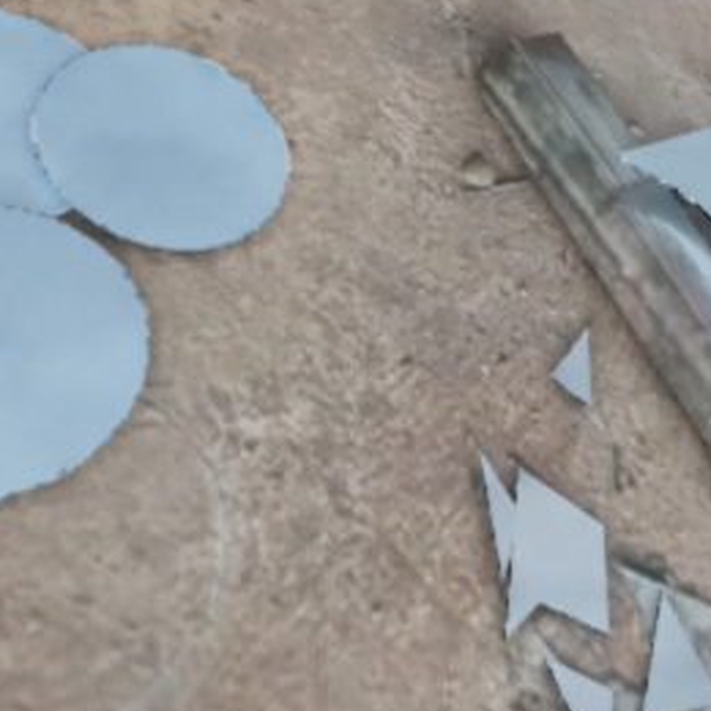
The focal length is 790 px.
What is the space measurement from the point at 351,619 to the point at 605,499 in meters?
0.149

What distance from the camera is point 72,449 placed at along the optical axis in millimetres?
319

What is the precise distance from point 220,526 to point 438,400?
0.118 metres

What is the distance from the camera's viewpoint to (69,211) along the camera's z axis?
0.353 m

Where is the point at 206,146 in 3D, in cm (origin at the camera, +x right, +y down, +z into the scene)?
(-7.1, -10.5, 38.7)

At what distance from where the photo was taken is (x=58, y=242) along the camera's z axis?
0.342 m

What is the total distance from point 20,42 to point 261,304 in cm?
16.5

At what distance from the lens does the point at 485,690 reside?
34.9 centimetres

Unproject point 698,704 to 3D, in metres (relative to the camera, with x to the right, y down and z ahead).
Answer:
(0.161, 0.157, 0.380)

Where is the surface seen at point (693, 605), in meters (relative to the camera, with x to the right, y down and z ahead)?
(0.172, 0.122, 0.405)

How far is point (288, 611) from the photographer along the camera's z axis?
0.330m

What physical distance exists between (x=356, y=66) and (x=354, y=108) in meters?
0.032

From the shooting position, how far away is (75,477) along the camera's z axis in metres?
0.318

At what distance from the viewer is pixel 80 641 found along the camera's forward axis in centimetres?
30.1

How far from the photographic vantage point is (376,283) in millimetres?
401

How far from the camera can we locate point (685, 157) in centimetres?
41.7
